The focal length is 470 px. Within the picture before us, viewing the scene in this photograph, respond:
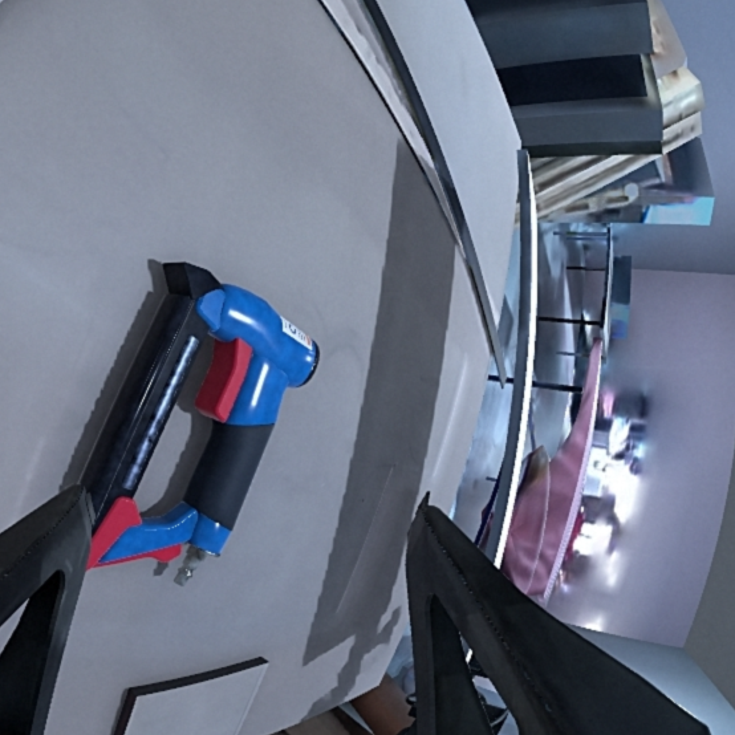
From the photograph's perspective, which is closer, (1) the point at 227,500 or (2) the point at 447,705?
(2) the point at 447,705

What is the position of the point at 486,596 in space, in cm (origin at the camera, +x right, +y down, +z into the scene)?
(2.1, 3.7, 6.9)

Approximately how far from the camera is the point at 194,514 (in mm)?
290

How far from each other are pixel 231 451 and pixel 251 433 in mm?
19

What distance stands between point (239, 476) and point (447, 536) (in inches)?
9.59

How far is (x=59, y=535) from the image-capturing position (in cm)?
7.0

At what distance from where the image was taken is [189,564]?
0.976 ft

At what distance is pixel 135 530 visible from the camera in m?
0.254

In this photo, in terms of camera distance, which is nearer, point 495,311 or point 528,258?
point 528,258

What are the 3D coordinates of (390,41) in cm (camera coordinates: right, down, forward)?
(4.6, -37.1, 45.5)

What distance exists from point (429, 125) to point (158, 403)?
19.38 inches

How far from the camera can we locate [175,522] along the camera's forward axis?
0.280 m

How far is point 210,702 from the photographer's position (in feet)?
1.173

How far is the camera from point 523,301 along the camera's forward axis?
17.93 inches

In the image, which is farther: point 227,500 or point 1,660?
point 227,500

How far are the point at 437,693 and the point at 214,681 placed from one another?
38.7 centimetres

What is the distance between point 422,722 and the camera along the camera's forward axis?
0.258 feet
